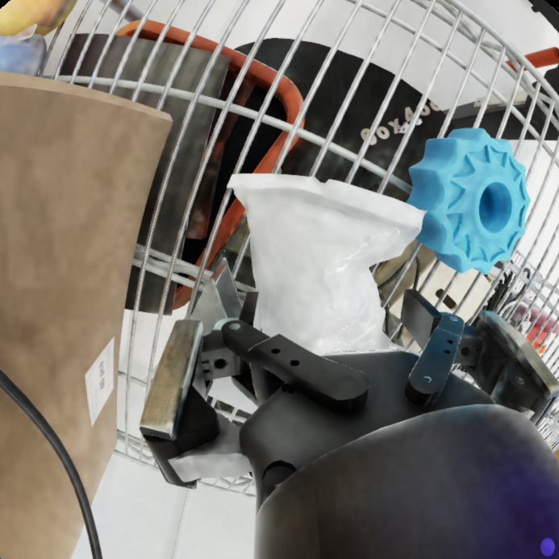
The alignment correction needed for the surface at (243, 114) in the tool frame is 52 millimetres to the left and 106 millimetres up.
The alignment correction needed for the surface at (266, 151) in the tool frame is 44 millimetres to the left and 95 millimetres up.
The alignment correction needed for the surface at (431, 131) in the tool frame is 228 millimetres to the right and 168 millimetres up.
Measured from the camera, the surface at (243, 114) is 131 millimetres away.
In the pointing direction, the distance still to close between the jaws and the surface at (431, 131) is 302 millimetres.
